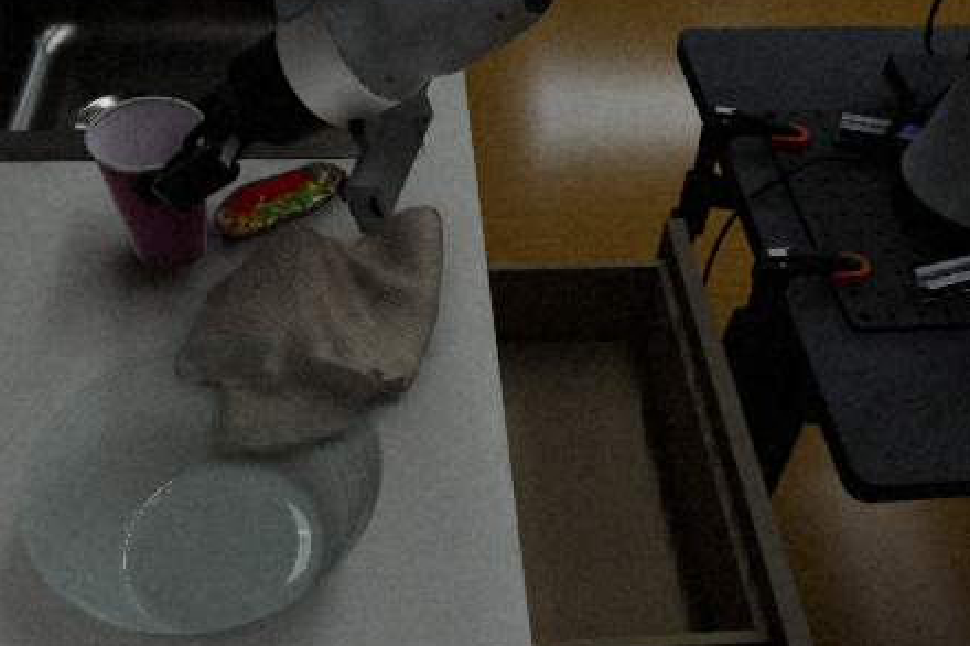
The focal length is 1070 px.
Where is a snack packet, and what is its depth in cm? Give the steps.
Position in the image: (311, 184)
Endpoints: (216, 225), (345, 171)
Size in pixels = sqrt((345 - 216)^2 + (225 - 171)^2) = 140 px
Real size: about 12.4 cm
Distance = focal length * real size / size in pixels = 1070 * 12.4 / 140 = 94.8 cm
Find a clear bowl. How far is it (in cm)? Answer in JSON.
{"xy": [230, 446], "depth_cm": 73.4}
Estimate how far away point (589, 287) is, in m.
1.007
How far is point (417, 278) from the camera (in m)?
0.827
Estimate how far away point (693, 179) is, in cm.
108.1
